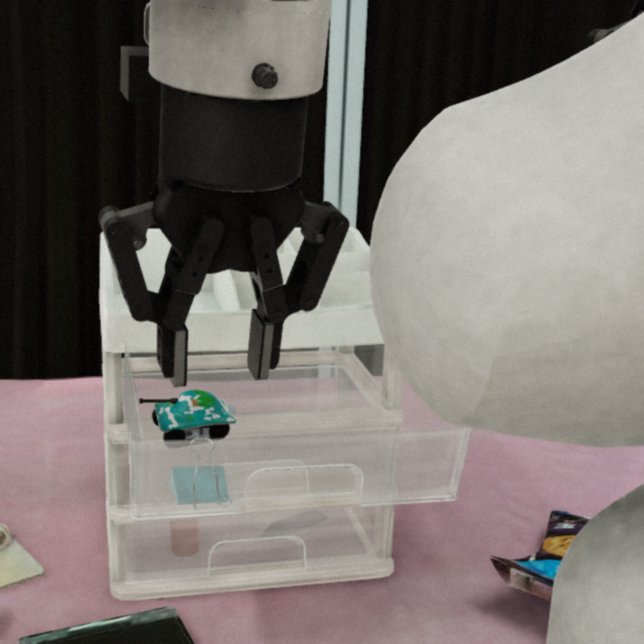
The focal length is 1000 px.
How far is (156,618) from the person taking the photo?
0.683m

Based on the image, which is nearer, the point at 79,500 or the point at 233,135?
the point at 233,135

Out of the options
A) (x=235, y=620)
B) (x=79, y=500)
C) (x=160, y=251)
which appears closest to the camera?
(x=235, y=620)

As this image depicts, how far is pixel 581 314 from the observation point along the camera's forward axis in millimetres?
247

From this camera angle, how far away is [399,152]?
137.1cm

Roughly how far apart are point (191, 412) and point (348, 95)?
2.642 ft

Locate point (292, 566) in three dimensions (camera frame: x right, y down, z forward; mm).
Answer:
(-23, 186, 760)

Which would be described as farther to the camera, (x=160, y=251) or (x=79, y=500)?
(x=79, y=500)

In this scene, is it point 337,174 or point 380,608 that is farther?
point 337,174

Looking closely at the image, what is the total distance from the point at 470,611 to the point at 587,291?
20.81 inches

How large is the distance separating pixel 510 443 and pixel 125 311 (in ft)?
1.631

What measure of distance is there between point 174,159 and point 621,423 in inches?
11.61

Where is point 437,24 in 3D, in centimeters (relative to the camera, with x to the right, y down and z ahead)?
(15.2, -39.3, 131.7)

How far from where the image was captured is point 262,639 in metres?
0.681

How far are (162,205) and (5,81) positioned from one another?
0.936 metres

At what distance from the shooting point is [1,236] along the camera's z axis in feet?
4.598

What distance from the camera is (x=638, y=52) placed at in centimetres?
24.5

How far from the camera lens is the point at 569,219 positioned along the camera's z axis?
243 millimetres

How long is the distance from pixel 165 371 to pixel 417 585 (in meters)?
0.305

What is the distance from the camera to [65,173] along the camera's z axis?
138.0 cm

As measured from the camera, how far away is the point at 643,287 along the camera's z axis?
23.9 centimetres

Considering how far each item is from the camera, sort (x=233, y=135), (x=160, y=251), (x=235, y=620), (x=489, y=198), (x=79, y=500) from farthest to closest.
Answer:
(x=79, y=500) → (x=160, y=251) → (x=235, y=620) → (x=233, y=135) → (x=489, y=198)

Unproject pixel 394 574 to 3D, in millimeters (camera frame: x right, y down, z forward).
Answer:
(56, 194, 769)
